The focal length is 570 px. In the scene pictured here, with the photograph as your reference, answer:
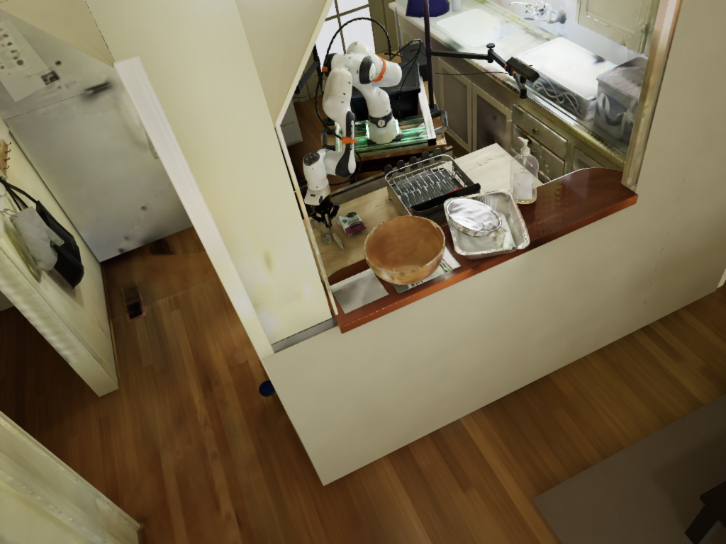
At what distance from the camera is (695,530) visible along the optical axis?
219.4 centimetres

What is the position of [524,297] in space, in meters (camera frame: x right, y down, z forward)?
(0.663, 0.106, 2.326)

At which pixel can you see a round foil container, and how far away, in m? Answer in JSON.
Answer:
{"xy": [463, 214], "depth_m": 2.052}

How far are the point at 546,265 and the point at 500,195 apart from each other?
349 mm

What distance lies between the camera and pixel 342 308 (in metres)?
1.95

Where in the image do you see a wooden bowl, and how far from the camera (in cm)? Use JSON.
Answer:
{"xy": [405, 258], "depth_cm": 204.4}

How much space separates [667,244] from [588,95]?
0.80m

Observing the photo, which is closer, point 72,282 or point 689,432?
point 689,432

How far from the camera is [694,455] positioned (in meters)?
2.48

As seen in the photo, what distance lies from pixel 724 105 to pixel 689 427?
4.645 feet

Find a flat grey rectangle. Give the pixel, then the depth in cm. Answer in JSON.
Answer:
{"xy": [354, 287], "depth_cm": 200.5}

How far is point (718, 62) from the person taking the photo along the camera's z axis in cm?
190.0

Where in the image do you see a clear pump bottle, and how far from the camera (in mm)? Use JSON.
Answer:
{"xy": [520, 167], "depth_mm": 2061}

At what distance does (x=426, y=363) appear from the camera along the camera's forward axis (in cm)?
233.5

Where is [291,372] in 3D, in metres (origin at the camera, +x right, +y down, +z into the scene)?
(-0.256, 0.359, 2.012)

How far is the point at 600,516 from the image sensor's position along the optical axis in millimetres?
2363

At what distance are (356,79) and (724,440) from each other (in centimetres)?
223.8

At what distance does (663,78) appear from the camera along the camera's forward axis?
1841mm

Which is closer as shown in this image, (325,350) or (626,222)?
(325,350)

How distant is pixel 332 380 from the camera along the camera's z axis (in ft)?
7.02

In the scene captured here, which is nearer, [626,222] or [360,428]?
[626,222]
